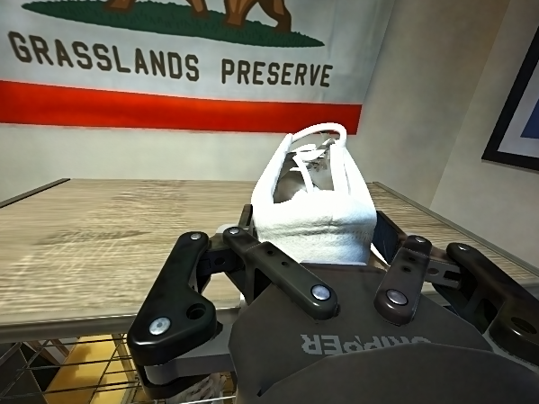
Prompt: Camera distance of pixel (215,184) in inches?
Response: 16.0 in

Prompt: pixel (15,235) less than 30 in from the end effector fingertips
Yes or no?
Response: Yes

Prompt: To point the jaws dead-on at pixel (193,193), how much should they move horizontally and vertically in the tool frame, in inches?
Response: Left 6.6 in and down 2.2 in

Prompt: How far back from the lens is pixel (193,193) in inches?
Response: 14.2 in

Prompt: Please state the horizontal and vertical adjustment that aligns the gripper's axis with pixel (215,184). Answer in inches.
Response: Left 5.6 in and down 2.3 in

